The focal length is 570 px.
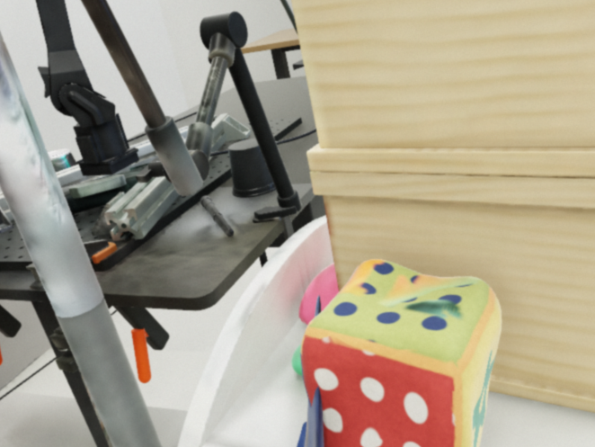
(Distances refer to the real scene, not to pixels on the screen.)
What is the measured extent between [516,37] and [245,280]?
209.6 centimetres

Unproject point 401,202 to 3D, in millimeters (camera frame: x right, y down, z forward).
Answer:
(42, -8, 231)

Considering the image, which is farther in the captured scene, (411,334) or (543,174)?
(543,174)

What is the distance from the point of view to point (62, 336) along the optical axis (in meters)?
0.617

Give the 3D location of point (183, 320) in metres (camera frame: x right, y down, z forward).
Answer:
(-0.403, 0.345, 2.056)

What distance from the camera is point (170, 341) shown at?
1.949 meters

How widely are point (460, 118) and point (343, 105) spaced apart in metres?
0.047

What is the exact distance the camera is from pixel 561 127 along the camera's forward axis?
186mm

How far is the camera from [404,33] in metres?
0.200

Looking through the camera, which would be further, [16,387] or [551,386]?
[16,387]

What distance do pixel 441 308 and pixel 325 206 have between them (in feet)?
0.283

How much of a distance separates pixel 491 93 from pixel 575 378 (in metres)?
0.118

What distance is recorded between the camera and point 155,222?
72.9 cm

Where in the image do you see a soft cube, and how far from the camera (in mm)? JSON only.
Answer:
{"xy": [380, 346], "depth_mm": 168}

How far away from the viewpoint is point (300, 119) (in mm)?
1145

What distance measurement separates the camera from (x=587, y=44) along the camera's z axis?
0.565ft

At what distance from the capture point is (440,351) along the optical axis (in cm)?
16.1

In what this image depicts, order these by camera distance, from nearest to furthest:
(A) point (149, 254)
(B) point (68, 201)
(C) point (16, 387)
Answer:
(A) point (149, 254), (B) point (68, 201), (C) point (16, 387)
